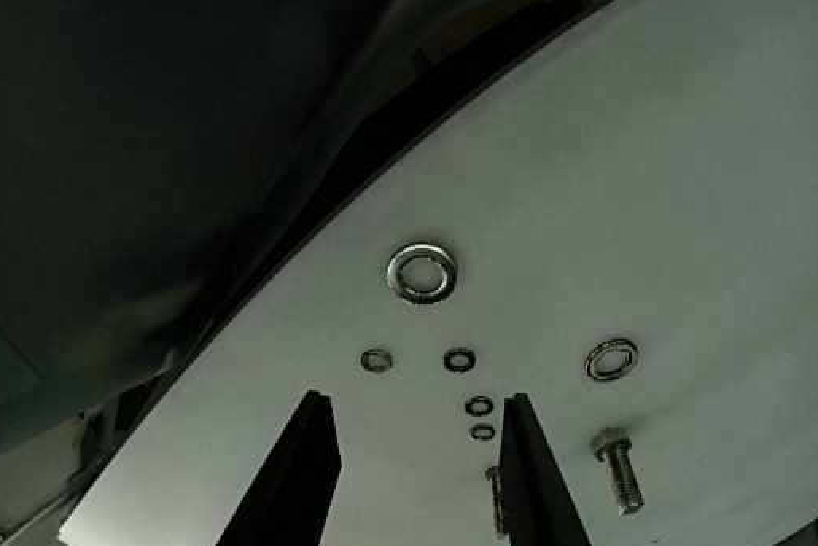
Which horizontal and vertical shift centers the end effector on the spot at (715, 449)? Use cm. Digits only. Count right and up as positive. (27.4, -17.1)
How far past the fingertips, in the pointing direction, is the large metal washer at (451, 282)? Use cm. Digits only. 9.9
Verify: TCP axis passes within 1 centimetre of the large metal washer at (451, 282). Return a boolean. false
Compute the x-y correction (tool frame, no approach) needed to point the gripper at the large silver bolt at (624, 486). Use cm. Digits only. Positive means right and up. (13.4, -12.9)
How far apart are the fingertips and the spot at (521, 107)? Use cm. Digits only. 13.7
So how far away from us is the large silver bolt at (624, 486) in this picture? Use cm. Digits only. 23.6
